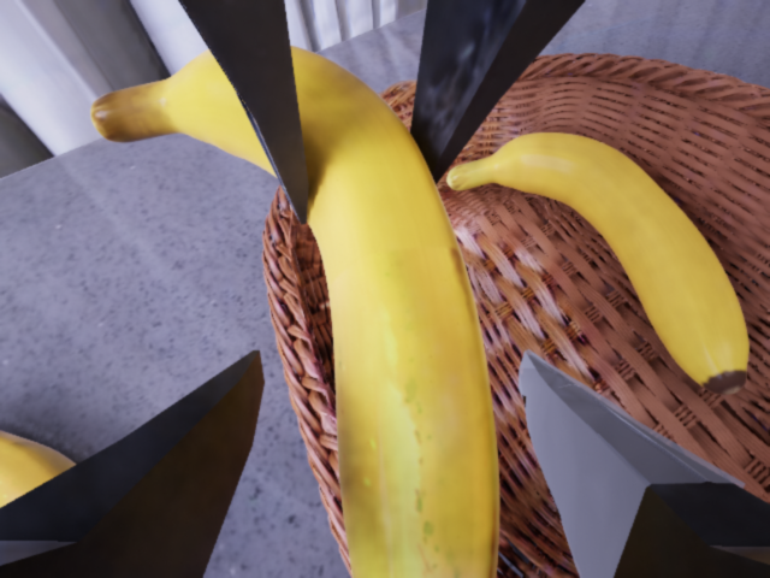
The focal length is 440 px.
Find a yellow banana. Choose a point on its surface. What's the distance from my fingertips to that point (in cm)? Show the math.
Where the fingertips would meet: at (391, 376), depth ≈ 11.0 cm
Yellow banana: at (702, 318), depth ≈ 19.2 cm
Forward = object depth - fingertip depth = 19.2 - 11.0 = 8.2 cm
Right of the fingertips ≈ 13.7 cm
Down from the fingertips ≈ -0.9 cm
Straight-line distance = √(forward² + right² + down²) = √(8.2² + 13.7² + (-0.9)²) = 16.0 cm
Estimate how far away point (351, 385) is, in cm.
9.8
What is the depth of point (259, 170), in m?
0.392
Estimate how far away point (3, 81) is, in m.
0.432
